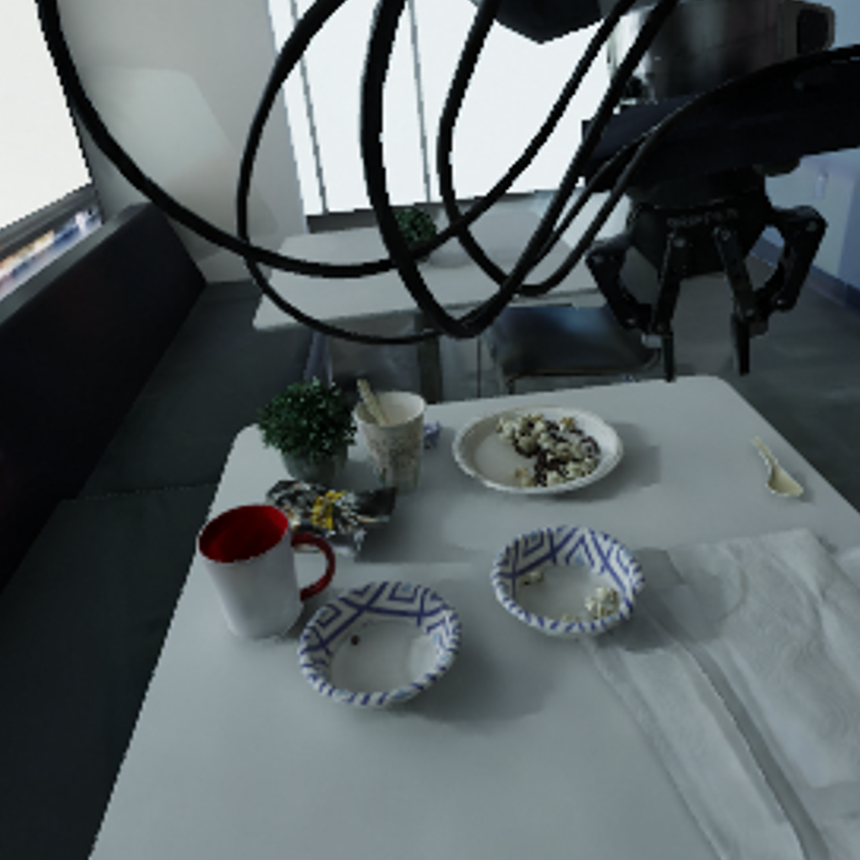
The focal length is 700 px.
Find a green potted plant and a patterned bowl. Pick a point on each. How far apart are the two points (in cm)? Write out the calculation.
Green potted plant: pixel (301, 447), depth ≈ 89.7 cm
Patterned bowl: pixel (583, 561), depth ≈ 75.2 cm
Offset in the image plane ≈ 34.6 cm
Depth offset = 89.7 − 75.2 = 14.5 cm
Straight-line distance = √(offset in the image plane² + depth offset²) = √(34.6² + 14.5²) = 37.5 cm
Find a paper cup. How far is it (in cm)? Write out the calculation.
Location: (403, 460)
Edge pixels: (390, 392), (390, 486)
Apparent size = 486 − 392 = 94 px
Real size ≈ 12.2 cm
Distance from the camera = focal length × real size ÷ apparent size = 700 × 12.2 ÷ 94 = 90.9 cm
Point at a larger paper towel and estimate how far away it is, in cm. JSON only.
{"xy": [807, 855], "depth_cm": 47.8}
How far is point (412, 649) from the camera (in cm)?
67.5
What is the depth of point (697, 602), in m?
0.696
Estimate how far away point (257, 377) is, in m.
1.905
